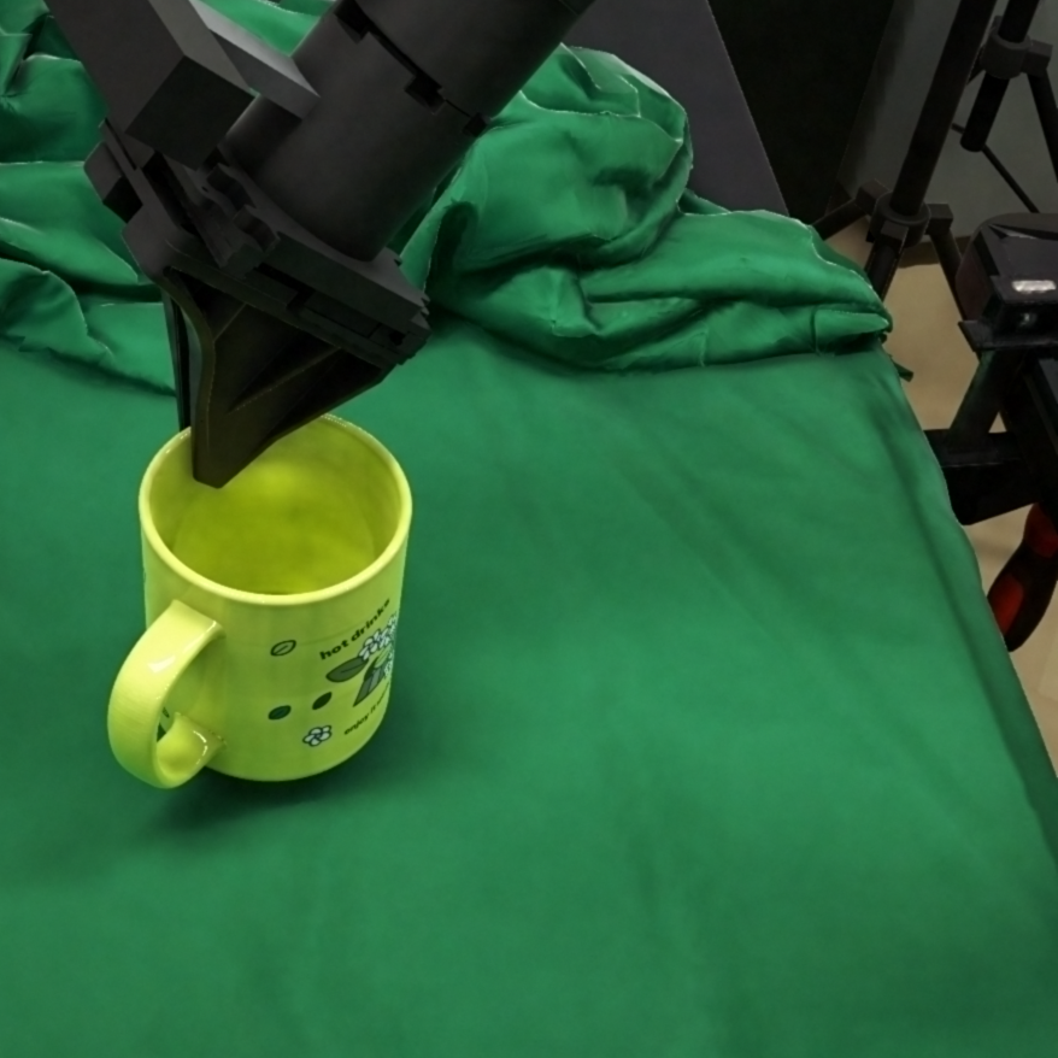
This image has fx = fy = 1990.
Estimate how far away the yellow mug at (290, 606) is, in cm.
64.0
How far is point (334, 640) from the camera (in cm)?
62.3
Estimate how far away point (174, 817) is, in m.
0.674
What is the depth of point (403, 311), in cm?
59.6
